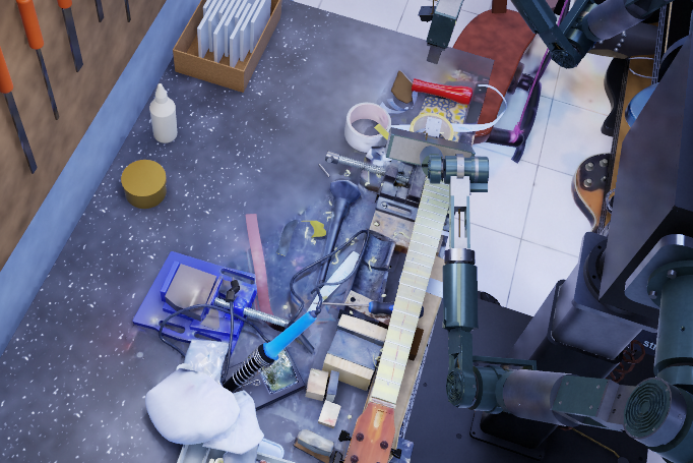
### how long the white plastic bag at (230,414) in real life
In meters, please. Round it. Leave out the unit.
0.2

### Is the width of the white plastic bag at (230,414) above 0.08 meters? Write 1 for yes and 0 for no.
1

